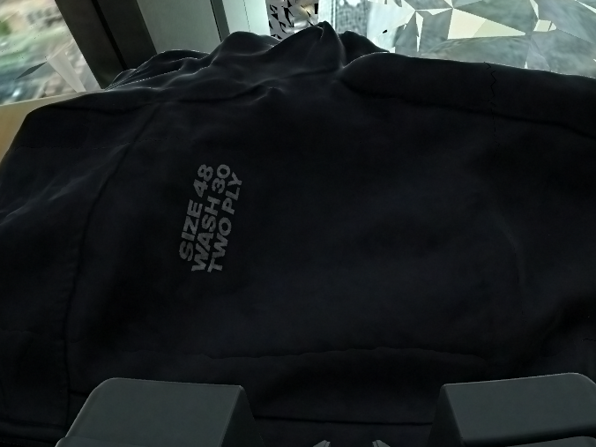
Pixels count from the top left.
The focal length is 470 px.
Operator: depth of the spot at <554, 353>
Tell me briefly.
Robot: About 7.1 inches.
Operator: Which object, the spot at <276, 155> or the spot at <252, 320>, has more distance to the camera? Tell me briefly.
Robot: The spot at <276, 155> is further away.
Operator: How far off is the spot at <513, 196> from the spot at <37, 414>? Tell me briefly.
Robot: It's about 9.7 inches.
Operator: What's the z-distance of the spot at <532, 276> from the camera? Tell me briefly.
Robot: About 7.4 inches from the camera.
